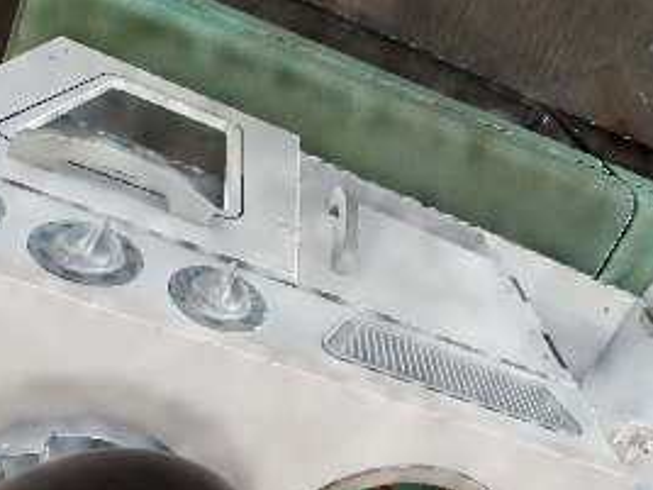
Q: camera-to-pixel (490, 132) minus camera-to-pixel (400, 354)? Measure in inches. No need to be exact. Tell me briefly.
A: 13 inches more distance.
Q: checking depth order, pixel (634, 393) or pixel (25, 227) nearer the camera? Answer in a sentence.
A: Pretty sure it's pixel (25, 227).
Q: In the actual world, pixel (400, 354) is how far from pixel (25, 227)? Measure in inches. No need to be exact. Tell me briefly.
A: 9 inches
Q: How much farther from the viewer is pixel (274, 176) than pixel (415, 369)? Measure in inches. No need to be exact. Tell me briefly.
A: By about 6 inches.
Q: Tell me how far it is between pixel (490, 132) and pixel (415, 369). Measure in inches. No need to be exact. Answer in a sentence.
A: The distance is about 17 inches.
Q: How far back from the lens is pixel (176, 274)? Measure in inches. No need to be exact. Answer in a sentence.
A: Pixel (176, 274) sits about 16 inches away.
Q: Give me the direct distance from pixel (176, 274) to pixel (634, 393). Measure in inches. No need to be exact. Tell me briefly.
A: approx 24 inches
